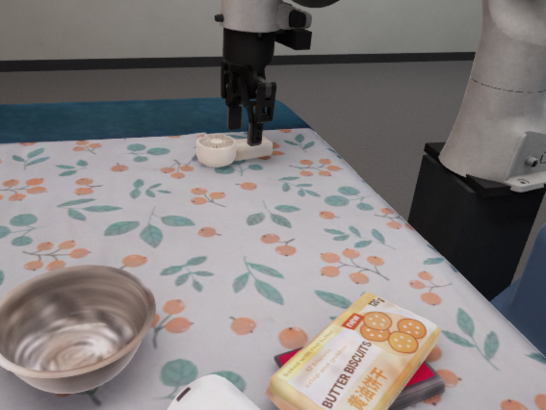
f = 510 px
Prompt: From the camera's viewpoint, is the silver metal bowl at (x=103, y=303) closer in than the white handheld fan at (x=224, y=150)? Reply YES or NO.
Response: YES

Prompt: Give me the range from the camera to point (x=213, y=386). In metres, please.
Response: Roughly 0.348 metres

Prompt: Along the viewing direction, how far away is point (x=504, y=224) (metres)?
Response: Roughly 0.823 metres

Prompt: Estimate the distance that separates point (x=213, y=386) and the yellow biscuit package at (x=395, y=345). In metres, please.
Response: Roughly 0.161 metres

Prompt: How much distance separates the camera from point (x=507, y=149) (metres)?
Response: Roughly 0.753 metres

